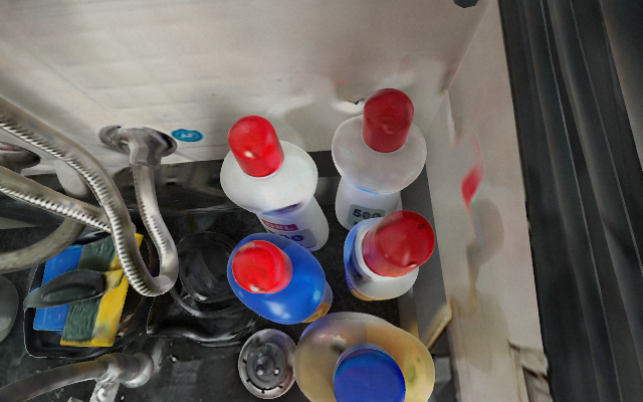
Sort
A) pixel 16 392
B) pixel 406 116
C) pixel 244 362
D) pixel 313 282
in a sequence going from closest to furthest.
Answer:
pixel 406 116, pixel 313 282, pixel 16 392, pixel 244 362

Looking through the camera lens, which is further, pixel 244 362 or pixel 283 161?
pixel 244 362

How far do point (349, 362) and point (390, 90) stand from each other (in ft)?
0.445

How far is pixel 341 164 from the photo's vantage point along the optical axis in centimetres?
22.9

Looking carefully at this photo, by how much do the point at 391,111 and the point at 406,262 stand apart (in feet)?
0.256

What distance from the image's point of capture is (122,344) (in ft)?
1.267

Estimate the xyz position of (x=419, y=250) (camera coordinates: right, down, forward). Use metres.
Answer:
(0.045, 0.023, 0.159)

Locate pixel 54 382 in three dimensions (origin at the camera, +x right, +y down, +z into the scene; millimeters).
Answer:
(-207, 141, 268)

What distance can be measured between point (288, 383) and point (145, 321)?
0.177 meters

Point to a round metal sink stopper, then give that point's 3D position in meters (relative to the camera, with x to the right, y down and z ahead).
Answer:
[267,382], at (-0.056, 0.188, 0.357)

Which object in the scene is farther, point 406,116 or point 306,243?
point 306,243

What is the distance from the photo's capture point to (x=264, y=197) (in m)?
0.217

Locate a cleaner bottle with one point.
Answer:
(391,260)

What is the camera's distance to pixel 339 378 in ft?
0.497

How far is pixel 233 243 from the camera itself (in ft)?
1.273

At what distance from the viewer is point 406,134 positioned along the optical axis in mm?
192

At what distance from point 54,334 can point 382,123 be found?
44.2 centimetres

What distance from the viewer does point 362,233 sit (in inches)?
8.76

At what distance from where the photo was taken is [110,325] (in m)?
0.334

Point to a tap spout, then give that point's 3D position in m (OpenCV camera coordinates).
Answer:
(9, 392), at (-0.212, 0.130, 0.234)
